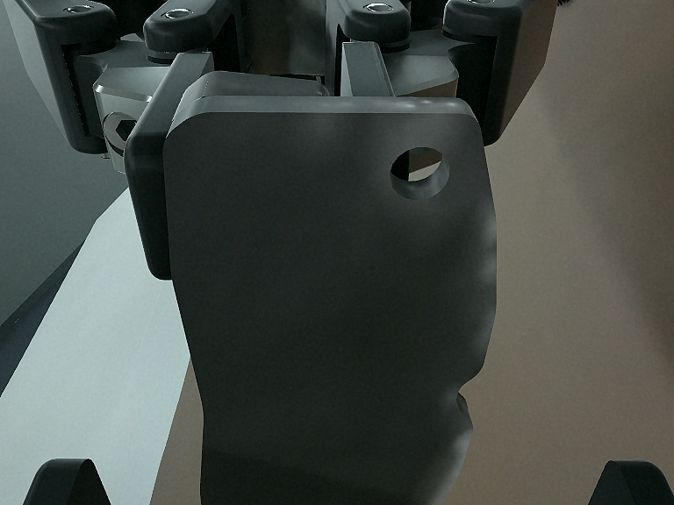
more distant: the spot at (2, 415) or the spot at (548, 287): spot at (2, 415)
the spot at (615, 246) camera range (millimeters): 323
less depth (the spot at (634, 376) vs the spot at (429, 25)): spot at (429, 25)
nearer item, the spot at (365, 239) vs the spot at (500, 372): spot at (365, 239)
